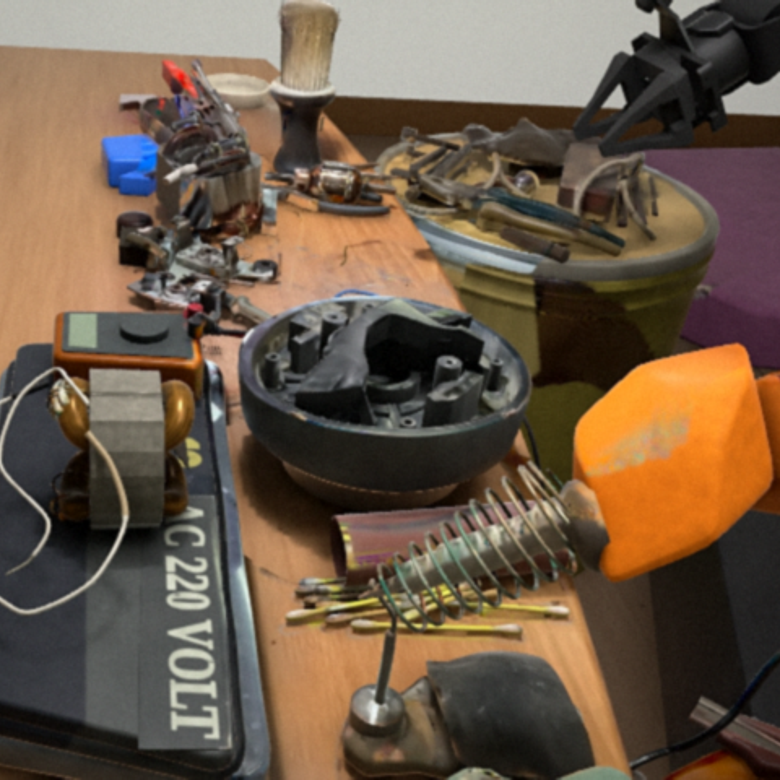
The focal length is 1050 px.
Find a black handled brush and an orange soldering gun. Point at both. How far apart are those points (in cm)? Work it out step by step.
Black handled brush: pixel (299, 108), depth: about 89.3 cm
Orange soldering gun: pixel (673, 411), depth: about 34.3 cm
Gap across the image: about 28.3 cm
Depth gap = 89.3 - 34.3 = 55.0 cm
Straight-line distance = sqrt(gap across the image^2 + depth gap^2) = sqrt(28.3^2 + 55.0^2) = 61.9 cm
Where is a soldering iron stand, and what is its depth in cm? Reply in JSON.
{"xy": [405, 746], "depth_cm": 39.7}
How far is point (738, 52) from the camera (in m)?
0.89
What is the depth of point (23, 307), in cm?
68.7
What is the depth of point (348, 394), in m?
0.49
